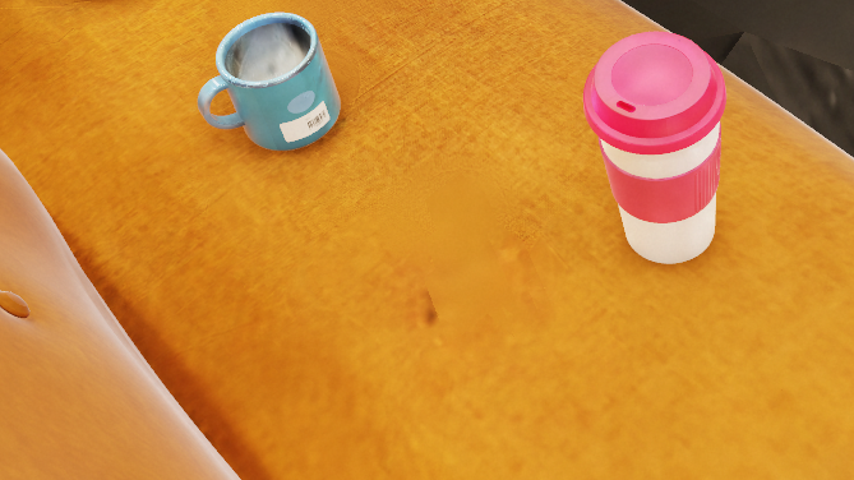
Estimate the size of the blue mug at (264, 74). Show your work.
True size ≈ 11.1 cm
Edges: (215, 54), (340, 106)
Apparent size = √((340 − 215)² + (106 − 54)²) = 135 px
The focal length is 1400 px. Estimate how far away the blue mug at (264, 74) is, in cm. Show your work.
Distance = focal length × true size ÷ apparent size = 1400 × 11.1 ÷ 135 = 115.1 cm
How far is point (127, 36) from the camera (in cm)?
127.5
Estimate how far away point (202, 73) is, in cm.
123.1
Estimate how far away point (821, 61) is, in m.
1.817
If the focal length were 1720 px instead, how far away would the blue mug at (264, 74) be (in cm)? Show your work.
Distance = focal length × true size ÷ apparent size = 1720 × 11.1 ÷ 135 = 141.4 cm
